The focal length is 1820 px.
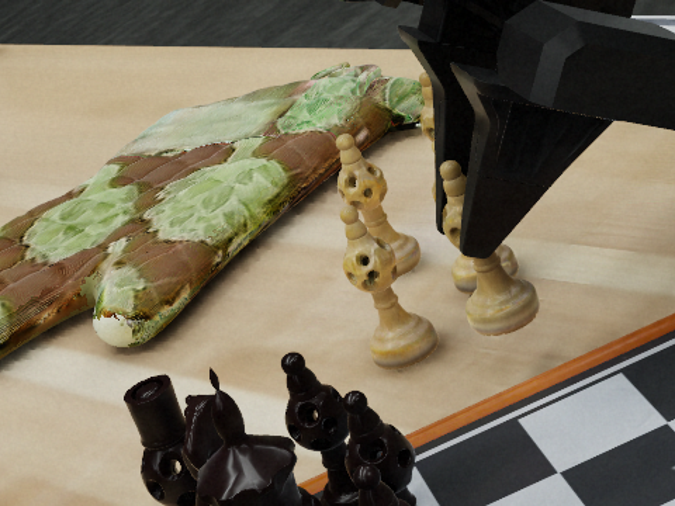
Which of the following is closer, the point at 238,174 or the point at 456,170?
the point at 456,170

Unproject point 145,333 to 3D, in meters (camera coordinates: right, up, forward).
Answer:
(-0.088, -0.037, 0.831)

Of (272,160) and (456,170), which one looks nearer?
(456,170)

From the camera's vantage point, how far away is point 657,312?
70.5cm

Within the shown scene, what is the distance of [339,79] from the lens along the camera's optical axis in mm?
982

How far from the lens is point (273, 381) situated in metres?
0.765

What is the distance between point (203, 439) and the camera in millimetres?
531

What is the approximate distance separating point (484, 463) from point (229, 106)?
43.4 centimetres

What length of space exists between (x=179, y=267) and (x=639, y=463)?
1.042 ft

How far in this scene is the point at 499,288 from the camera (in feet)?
2.220

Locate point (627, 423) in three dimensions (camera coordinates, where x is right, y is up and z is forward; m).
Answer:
(0.097, -0.057, 0.608)

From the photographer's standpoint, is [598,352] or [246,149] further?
[246,149]

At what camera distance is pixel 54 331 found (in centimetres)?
89.1

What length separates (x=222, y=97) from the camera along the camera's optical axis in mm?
1108

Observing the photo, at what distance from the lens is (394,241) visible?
0.809 m

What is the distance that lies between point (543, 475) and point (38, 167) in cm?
58.8

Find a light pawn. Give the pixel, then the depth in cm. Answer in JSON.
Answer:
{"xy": [495, 294], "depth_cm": 67.7}

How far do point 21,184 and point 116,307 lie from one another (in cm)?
29.3
